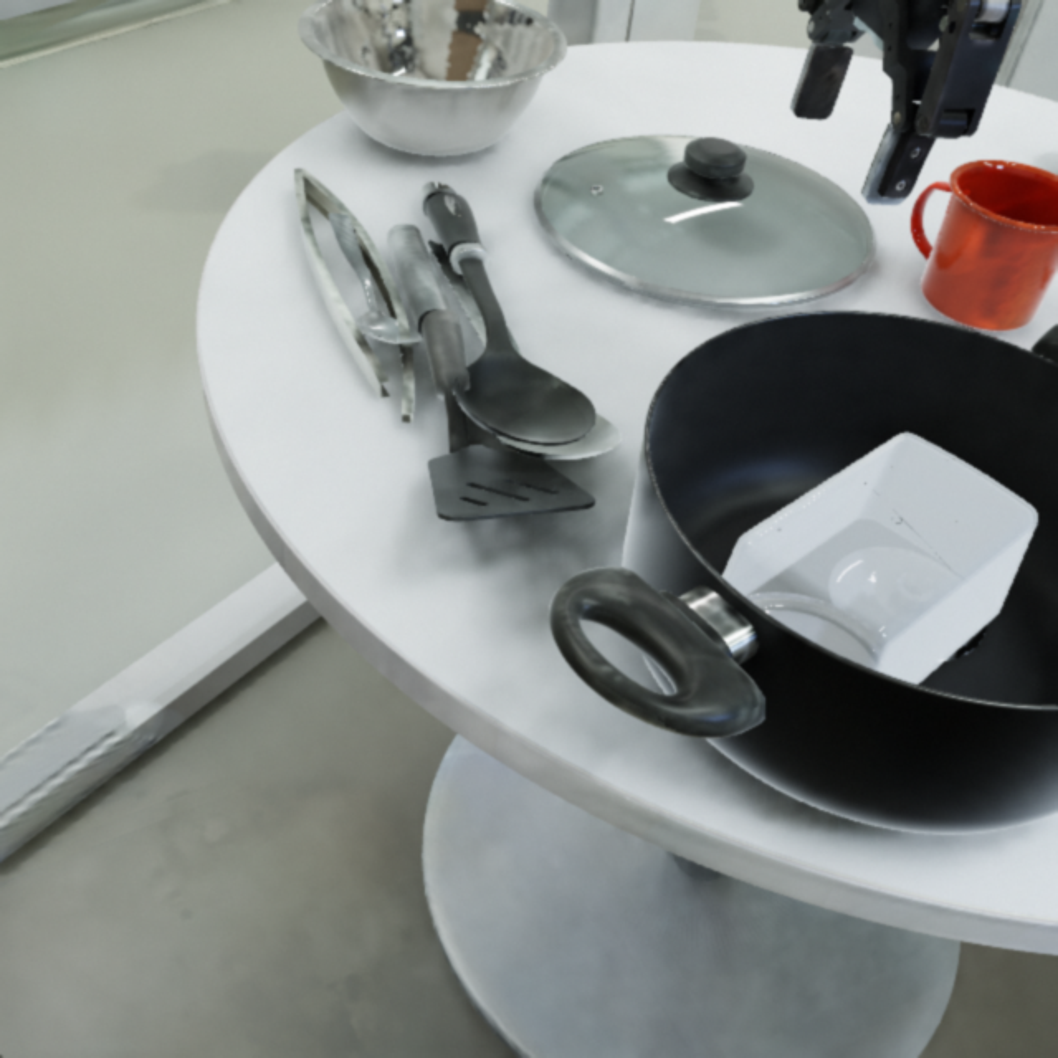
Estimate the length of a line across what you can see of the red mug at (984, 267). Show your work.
True size ≈ 11.4 cm
Edges: (984, 160), (984, 330)
Apparent size = 330 - 160 = 170 px
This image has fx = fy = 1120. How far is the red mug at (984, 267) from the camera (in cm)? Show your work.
Depth = focal length × true size / apparent size = 1120 × 11.4 / 170 = 75.1 cm
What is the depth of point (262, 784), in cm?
128.0
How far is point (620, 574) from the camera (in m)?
0.406
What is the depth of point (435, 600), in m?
0.531
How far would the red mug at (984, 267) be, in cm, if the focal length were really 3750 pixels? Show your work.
Depth = focal length × true size / apparent size = 3750 × 11.4 / 170 = 251.5 cm
